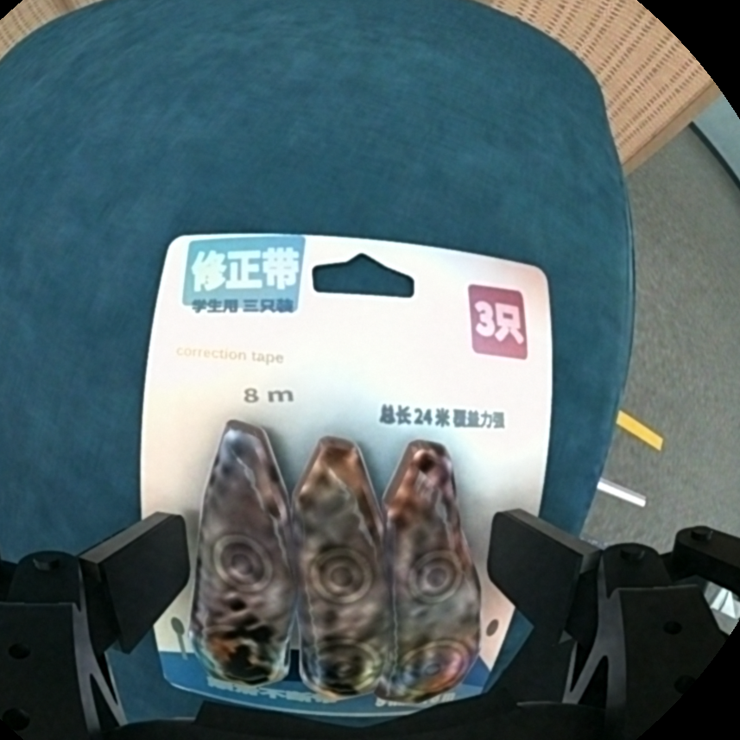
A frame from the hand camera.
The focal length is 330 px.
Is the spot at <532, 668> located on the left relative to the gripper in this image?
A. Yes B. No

B. No

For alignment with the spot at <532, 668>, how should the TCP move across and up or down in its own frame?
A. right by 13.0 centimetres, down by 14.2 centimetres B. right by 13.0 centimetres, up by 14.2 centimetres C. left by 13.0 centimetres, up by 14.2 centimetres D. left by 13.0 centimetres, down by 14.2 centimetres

A. right by 13.0 centimetres, down by 14.2 centimetres

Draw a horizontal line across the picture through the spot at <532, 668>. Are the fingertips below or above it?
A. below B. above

B. above

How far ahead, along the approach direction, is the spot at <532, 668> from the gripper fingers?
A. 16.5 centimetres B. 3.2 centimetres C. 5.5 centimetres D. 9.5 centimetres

C. 5.5 centimetres

